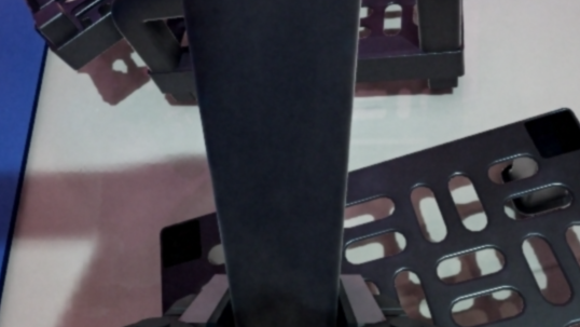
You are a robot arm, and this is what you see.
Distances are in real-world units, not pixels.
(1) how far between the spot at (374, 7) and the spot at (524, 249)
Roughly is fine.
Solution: approximately 17 cm
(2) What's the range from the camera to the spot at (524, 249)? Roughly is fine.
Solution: approximately 26 cm
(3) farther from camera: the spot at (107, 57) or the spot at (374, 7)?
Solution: the spot at (107, 57)
